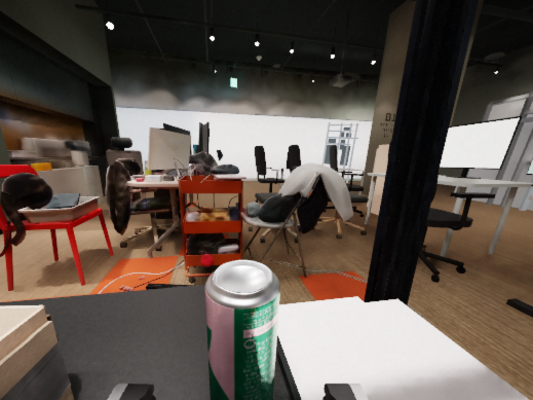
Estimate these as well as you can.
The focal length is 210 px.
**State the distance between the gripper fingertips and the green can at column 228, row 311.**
0.038m.

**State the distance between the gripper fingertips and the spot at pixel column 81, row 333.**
0.266m.

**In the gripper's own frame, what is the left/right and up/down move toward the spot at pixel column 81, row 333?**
Left by 0.202m, down by 0.101m.

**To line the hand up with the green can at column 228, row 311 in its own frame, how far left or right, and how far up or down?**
Left by 0.008m, up by 0.015m.

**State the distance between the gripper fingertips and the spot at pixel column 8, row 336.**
0.156m.

